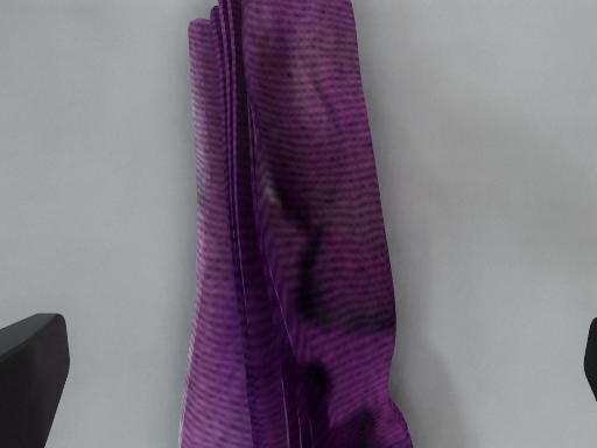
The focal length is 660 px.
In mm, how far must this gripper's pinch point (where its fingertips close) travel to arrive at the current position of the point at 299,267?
20

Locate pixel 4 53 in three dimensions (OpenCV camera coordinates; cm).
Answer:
(-7.7, -4.5, 17.3)

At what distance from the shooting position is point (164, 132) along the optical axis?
17.2cm

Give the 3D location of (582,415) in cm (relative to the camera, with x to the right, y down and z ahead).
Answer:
(7.3, 4.9, 17.0)

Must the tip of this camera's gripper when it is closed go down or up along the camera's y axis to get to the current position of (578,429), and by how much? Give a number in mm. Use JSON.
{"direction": "down", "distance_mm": 32}

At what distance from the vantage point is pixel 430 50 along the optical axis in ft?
0.574

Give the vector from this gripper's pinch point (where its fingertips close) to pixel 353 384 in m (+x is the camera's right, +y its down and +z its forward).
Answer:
(0.006, 0.012, 0.025)

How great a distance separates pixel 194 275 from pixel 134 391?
0.033 metres

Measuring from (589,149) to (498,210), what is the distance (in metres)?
0.029

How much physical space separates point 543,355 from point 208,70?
11.0cm

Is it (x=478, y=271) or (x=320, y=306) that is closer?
(x=320, y=306)

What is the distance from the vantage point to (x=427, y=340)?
0.170 metres

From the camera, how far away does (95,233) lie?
17.1 centimetres

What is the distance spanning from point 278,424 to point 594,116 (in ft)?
0.373

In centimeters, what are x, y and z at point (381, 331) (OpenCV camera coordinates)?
(1.8, 2.3, 14.2)

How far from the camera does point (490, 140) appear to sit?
174 mm

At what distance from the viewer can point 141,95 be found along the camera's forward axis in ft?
0.568

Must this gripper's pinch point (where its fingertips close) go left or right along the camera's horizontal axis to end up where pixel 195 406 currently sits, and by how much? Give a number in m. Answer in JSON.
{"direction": "left", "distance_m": 0.027}

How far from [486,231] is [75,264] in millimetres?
106

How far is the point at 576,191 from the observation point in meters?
0.173

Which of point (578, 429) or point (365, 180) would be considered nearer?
point (365, 180)

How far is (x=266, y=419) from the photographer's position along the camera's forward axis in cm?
13.8

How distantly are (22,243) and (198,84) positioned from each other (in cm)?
6.4

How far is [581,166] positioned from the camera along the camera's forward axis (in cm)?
17.4

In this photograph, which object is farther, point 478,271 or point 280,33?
point 478,271
